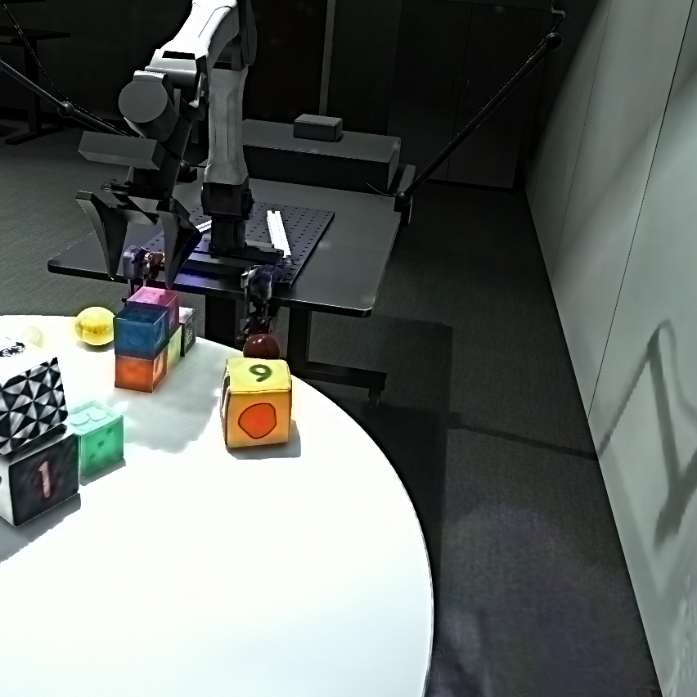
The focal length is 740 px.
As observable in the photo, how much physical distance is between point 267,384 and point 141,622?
0.996 feet

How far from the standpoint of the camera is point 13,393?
2.321 feet

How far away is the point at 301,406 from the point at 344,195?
992 millimetres

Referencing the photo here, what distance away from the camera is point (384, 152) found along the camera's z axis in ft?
6.459

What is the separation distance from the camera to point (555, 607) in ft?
5.642

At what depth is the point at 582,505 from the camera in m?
2.053

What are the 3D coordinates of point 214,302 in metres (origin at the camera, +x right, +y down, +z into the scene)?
(-0.252, -0.089, 1.398)

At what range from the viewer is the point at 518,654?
1596 mm

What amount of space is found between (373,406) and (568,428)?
627 mm

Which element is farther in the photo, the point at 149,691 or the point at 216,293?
the point at 216,293

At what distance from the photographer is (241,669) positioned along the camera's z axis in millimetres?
638

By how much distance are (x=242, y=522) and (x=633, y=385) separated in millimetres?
1470

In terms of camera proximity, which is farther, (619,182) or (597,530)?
(619,182)

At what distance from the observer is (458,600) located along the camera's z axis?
171.4 cm

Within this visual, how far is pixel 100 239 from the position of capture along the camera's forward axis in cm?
91.0

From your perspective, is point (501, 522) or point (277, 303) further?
point (501, 522)

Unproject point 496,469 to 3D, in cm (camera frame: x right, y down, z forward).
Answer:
(42.3, 34.4, 216.5)
